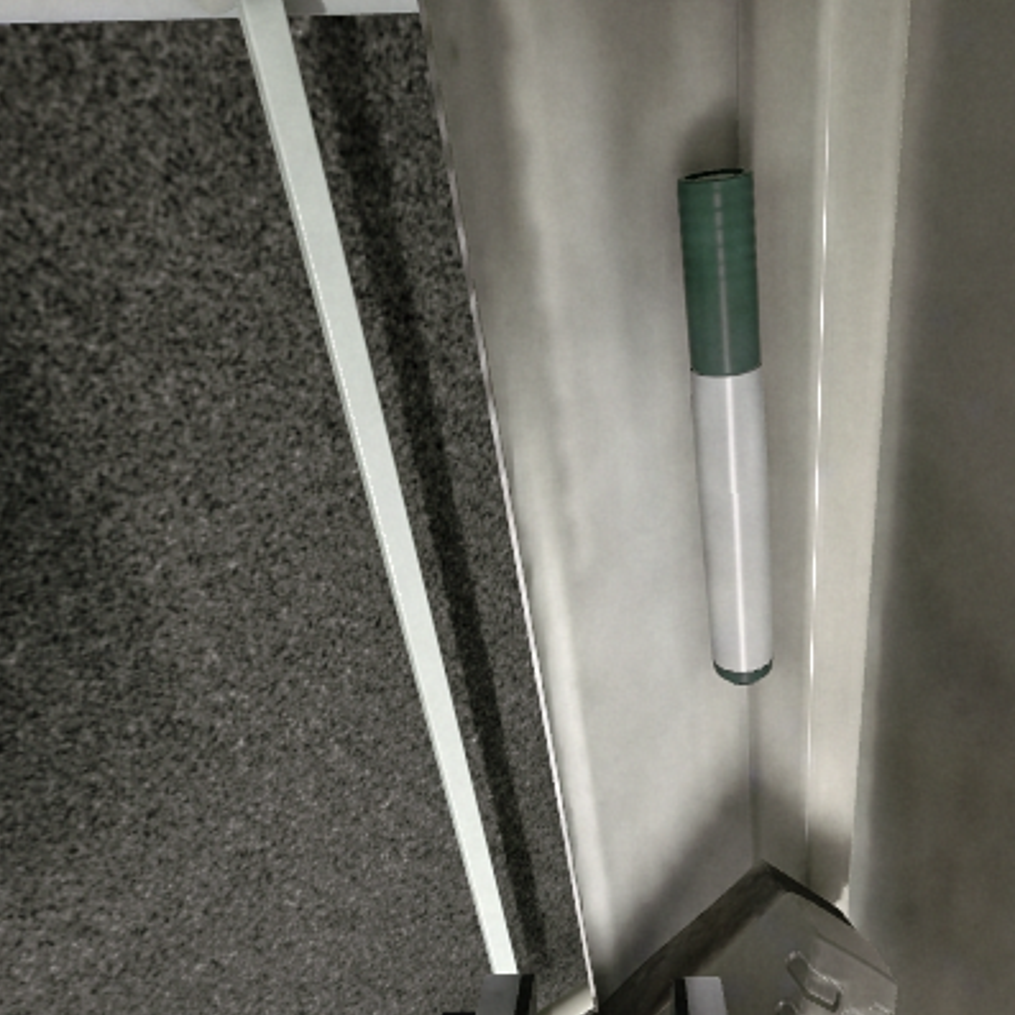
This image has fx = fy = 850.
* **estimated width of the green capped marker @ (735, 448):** 1.8 cm.
